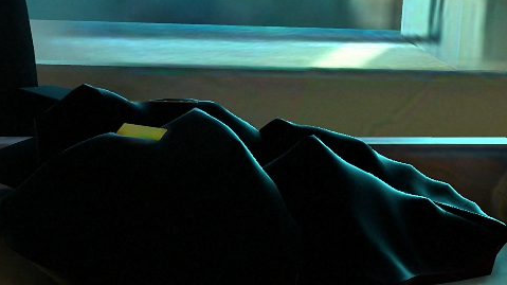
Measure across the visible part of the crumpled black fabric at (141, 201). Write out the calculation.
Physical size ≈ 22.6 cm
Edge pixels: (12, 189), (290, 215)
Size in pixels = √((290 - 12)² + (215 - 189)²) = 279 px
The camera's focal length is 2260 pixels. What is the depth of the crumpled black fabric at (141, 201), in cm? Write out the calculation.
Depth = focal length · physical size / size in pixels = 2260 · 22.6 / 279 = 183.1 cm
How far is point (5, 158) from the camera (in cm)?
186.9
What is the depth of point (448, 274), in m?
1.89
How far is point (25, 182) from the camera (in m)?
1.82
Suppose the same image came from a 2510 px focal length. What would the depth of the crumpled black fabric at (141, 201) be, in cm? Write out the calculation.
Depth = focal length · physical size / size in pixels = 2510 · 22.6 / 279 = 203.3 cm
